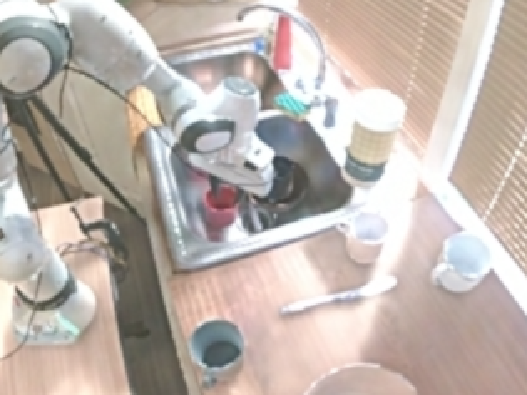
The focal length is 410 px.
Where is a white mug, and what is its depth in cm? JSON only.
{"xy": [467, 255], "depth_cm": 76.5}
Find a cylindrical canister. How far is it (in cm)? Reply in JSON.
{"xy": [367, 158], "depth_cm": 87.4}
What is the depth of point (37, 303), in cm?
68.9
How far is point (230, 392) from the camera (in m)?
0.604
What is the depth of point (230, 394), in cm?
60.1
